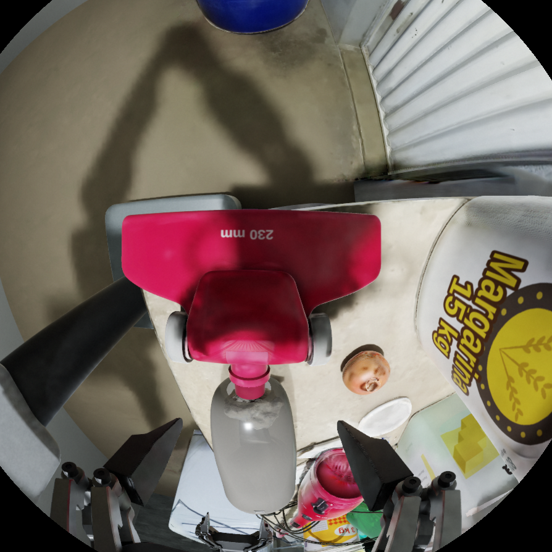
**Question:** Find which of the round orange-brown produce near (x=369, y=365) and the clear grey dust canister near (x=244, y=438) lies farther from the camera.
**Answer:** The round orange-brown produce

**Question:** farther from camera: the surface at (x=158, y=318) or the surface at (x=108, y=321)?
**Answer:** The surface at (x=108, y=321)

**Question:** Which of the surface at (x=197, y=441) and the surface at (x=492, y=365) is at the front, depth-wise?
**Answer:** The surface at (x=492, y=365)

**Question:** How far would I have to move to get from the clear grey dust canister near (x=244, y=438) to the surface at (x=382, y=204) in a straight line (cm)? Round it.
**Answer:** 23 cm

**Question:** Out of the surface at (x=382, y=204) and the surface at (x=418, y=324), which is closer in?
**Answer:** The surface at (x=382, y=204)

